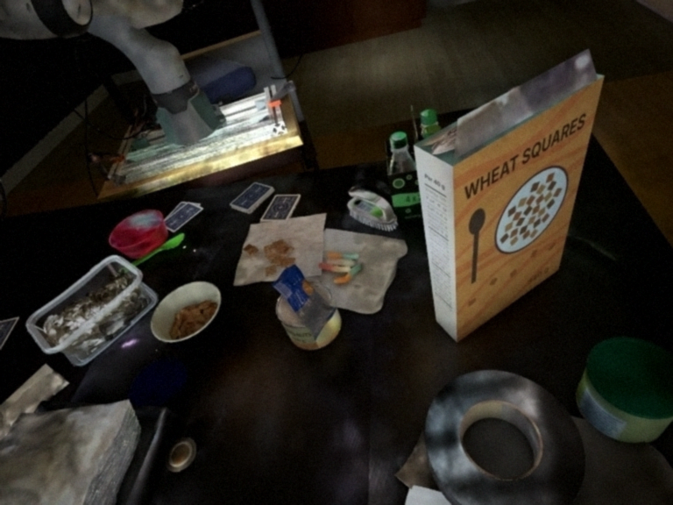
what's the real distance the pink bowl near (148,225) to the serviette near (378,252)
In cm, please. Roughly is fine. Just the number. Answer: 55
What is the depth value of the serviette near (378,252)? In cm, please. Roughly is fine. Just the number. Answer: 70
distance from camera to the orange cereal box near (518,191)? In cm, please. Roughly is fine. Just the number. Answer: 42
